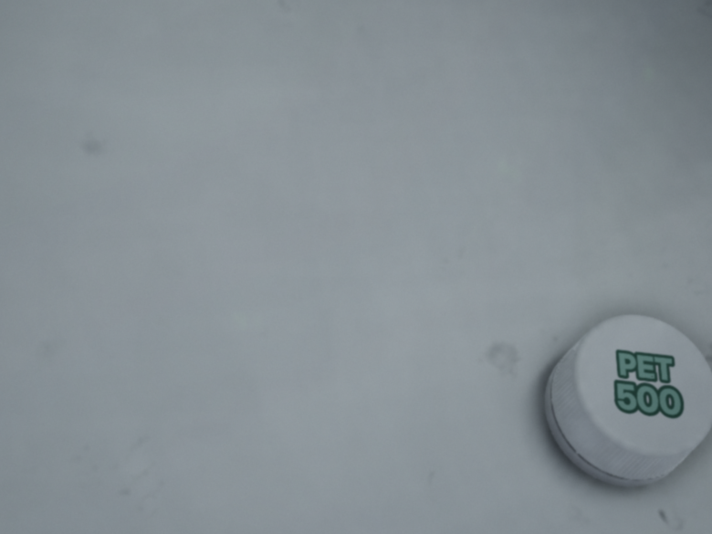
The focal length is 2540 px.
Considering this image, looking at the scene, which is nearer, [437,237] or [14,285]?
[14,285]

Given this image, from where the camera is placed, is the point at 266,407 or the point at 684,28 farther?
the point at 684,28

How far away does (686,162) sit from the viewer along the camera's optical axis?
1.717ft

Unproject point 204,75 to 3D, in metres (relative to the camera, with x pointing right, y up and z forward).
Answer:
(-0.030, 0.037, 0.496)

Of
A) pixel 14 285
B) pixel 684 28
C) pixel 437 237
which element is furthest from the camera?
pixel 684 28

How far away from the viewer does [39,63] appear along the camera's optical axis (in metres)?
0.486

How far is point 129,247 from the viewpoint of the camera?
474 millimetres

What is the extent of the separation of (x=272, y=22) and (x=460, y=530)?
0.111 m

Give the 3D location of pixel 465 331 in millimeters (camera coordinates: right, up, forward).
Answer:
(21, -12, 488)

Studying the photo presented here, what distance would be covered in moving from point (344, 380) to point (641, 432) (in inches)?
2.21

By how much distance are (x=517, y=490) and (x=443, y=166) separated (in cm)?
6.9

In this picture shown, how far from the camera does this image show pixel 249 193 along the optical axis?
48.7cm

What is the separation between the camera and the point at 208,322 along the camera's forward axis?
472mm

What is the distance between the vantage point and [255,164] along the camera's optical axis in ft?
1.610

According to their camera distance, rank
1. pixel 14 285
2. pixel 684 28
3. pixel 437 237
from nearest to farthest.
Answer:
pixel 14 285 → pixel 437 237 → pixel 684 28

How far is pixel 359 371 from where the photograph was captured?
1.565 ft

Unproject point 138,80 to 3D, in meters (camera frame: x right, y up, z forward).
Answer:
(-0.042, 0.036, 0.491)

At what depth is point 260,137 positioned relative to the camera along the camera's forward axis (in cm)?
49.4

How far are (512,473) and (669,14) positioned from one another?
11.8cm

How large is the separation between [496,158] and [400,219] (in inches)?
1.06

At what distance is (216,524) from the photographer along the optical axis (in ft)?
1.489

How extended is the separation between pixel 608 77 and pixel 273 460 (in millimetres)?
119
